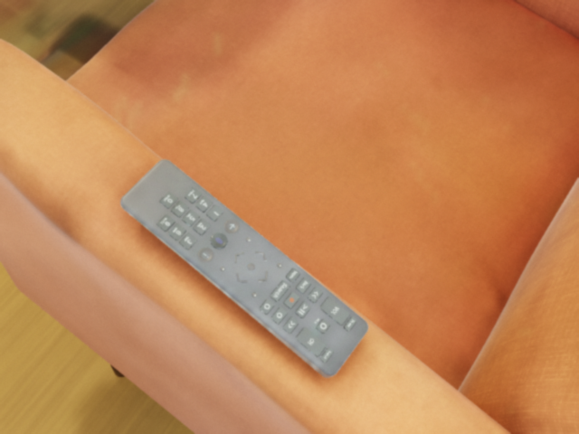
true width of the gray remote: 0.046 m
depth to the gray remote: 0.458 m
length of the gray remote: 0.176 m
